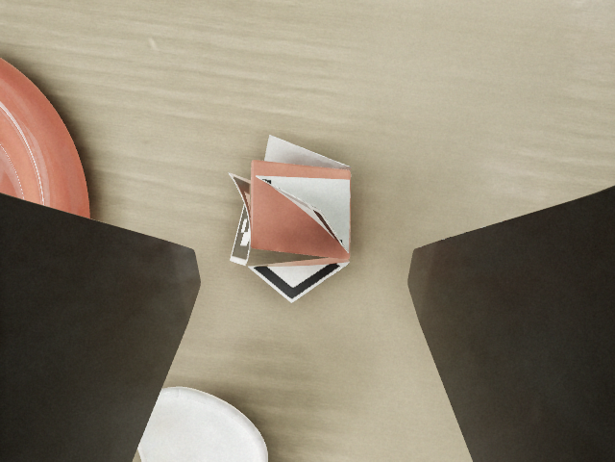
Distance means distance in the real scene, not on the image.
* **d(point (x=71, y=195), point (x=288, y=87)):** 0.084 metres
* **point (x=492, y=412)-point (x=71, y=195) closer to camera:** point (x=492, y=412)
* **point (x=219, y=400) to point (x=492, y=412) dist:** 0.078 metres
* **3D distance between point (x=426, y=293) and point (x=548, y=176):** 0.084 metres
* **farther from lens, point (x=219, y=400) or point (x=426, y=293):** point (x=219, y=400)
* **point (x=501, y=208) distance to camera:** 0.141 metres
* **point (x=288, y=87) camera depth:** 0.143 metres
